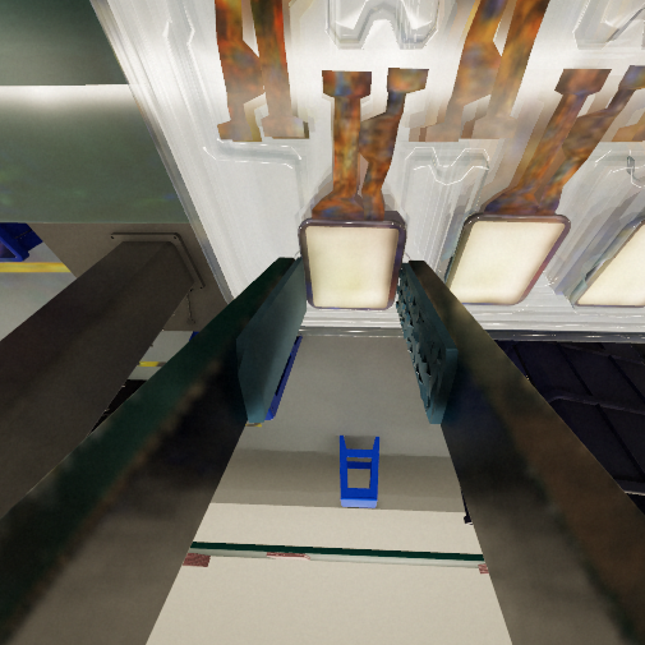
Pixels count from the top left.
Q: Has the spot at pixel (437, 294) got more than 3 centimeters of space between it and the camera?
A: Yep.
Q: Now determine: the small screen located at (369, 262) or the spot at pixel (614, 462), which is farther from the camera? Use a full sentence.
A: Of the small screen located at (369, 262) and the spot at pixel (614, 462), the more distant from the viewpoint is the spot at pixel (614, 462).
Q: quick check: the spot at pixel (643, 425) or the spot at pixel (471, 222) closer to cam? Use a full sentence.
A: Of the spot at pixel (471, 222) and the spot at pixel (643, 425), the one nearer the lens is the spot at pixel (471, 222).
Q: Which is closer: the spot at pixel (133, 307), the spot at pixel (501, 240)? Use a full sentence.
A: Between the spot at pixel (133, 307) and the spot at pixel (501, 240), the one closer to the camera is the spot at pixel (501, 240).
Q: In this picture, how far from the camera is the spot at pixel (314, 368)? A rough figure will do. Use a full sentence.
A: Relative to the camera, the spot at pixel (314, 368) sits at a depth of 160 centimeters.
